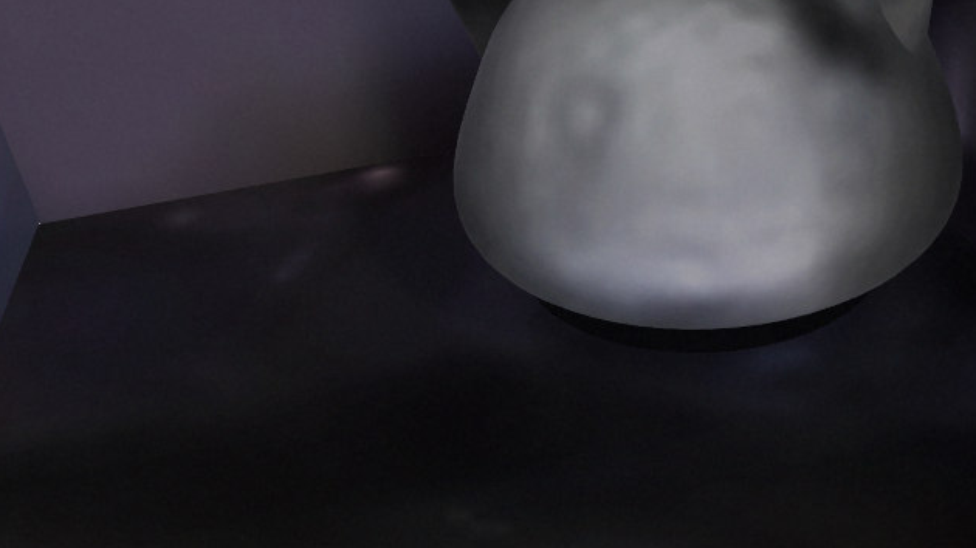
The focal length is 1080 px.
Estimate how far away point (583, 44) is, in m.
0.245
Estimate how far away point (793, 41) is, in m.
0.233
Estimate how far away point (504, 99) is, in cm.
26.2
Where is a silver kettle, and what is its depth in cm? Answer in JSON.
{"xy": [826, 92], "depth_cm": 23.4}
